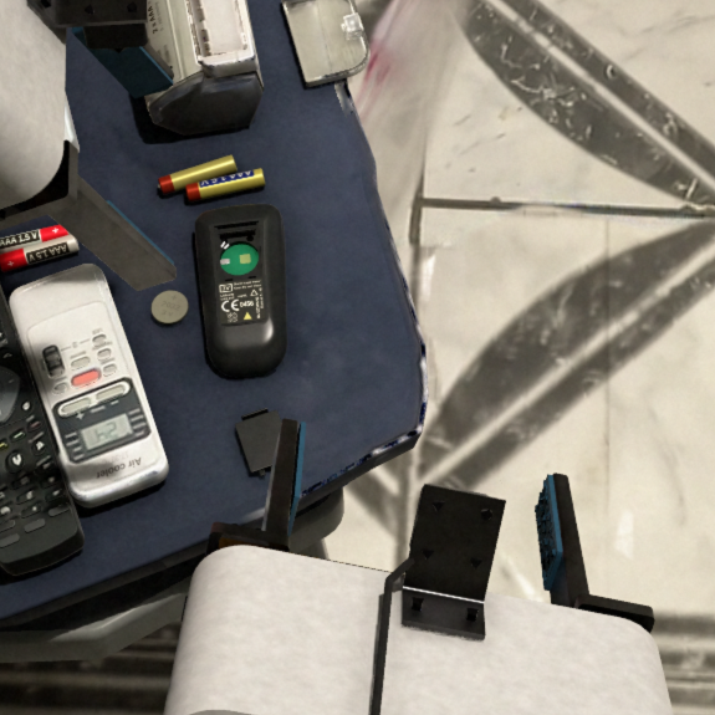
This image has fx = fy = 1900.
Measured from the camera, pixel (0, 622) is 0.944 m away.
The camera is separated from the gold battery near (228, 164) by 1.033 m.
From the clear plastic lid near (332, 42) to the white remote control near (49, 311) it is 0.228 m.
Measured from the camera, the white remote control near (49, 311) is 0.988 m away.
From the gold battery near (228, 164) to the black glucose meter near (255, 260) it is 0.066 m.
The 3D distance between pixel (438, 515) and pixel (159, 413) comes to 0.388 m.
